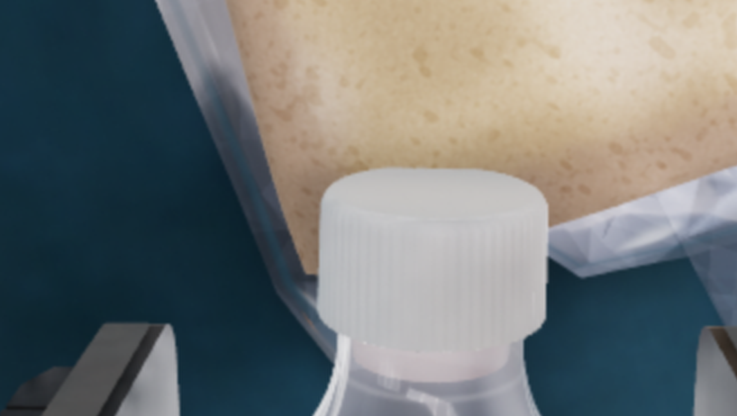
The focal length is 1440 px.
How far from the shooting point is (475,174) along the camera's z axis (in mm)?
203

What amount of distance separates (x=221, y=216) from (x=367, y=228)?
52 millimetres

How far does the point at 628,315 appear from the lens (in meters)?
0.231

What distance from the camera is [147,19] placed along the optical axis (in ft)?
0.728

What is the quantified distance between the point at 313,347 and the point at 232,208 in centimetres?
2.7

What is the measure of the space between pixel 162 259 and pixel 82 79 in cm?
3.1

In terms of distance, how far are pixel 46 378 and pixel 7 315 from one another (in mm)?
94

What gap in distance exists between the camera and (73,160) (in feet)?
0.750

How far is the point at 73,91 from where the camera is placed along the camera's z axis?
226 millimetres

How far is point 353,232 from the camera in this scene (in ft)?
0.607

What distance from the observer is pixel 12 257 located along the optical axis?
23.3 cm

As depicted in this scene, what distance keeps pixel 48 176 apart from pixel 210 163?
2.6cm

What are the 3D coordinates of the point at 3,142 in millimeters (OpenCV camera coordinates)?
(-58, -10, 228)

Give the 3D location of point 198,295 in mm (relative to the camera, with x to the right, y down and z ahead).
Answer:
(-28, 14, 234)

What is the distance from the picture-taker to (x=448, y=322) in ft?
0.602

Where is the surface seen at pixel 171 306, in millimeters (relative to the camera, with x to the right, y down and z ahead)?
(-32, 16, 234)

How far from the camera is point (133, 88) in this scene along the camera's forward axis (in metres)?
0.225
